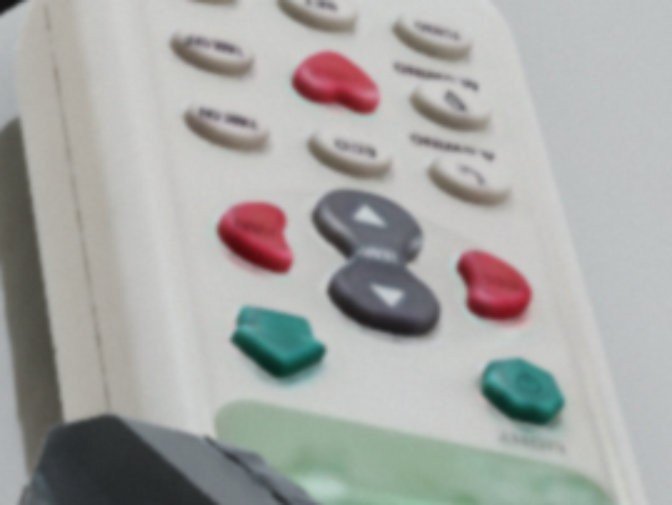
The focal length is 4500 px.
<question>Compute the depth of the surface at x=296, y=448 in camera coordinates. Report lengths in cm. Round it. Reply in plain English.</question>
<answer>The distance between the lens and the surface at x=296, y=448 is 39 centimeters.</answer>
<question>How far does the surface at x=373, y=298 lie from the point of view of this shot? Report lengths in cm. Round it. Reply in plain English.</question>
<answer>Relative to the camera, the surface at x=373, y=298 sits at a depth of 41 centimeters.</answer>
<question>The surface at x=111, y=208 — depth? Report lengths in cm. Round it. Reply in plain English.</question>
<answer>The z-distance from the camera to the surface at x=111, y=208 is 41 centimeters.</answer>
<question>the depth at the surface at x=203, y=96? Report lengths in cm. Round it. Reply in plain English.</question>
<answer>The photo places the surface at x=203, y=96 at a depth of 43 centimeters.</answer>
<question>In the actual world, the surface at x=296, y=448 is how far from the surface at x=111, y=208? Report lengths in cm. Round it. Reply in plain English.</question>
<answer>As the crow flies, the surface at x=296, y=448 to the surface at x=111, y=208 is 4 centimeters.</answer>
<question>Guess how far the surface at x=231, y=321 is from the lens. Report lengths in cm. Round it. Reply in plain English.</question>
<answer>In camera coordinates, the surface at x=231, y=321 has a depth of 40 centimeters.</answer>
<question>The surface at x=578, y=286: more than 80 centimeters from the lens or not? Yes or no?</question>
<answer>no</answer>
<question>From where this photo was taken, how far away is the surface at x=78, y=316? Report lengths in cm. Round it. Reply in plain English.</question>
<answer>Measured from the camera, the surface at x=78, y=316 is 42 centimeters away.</answer>
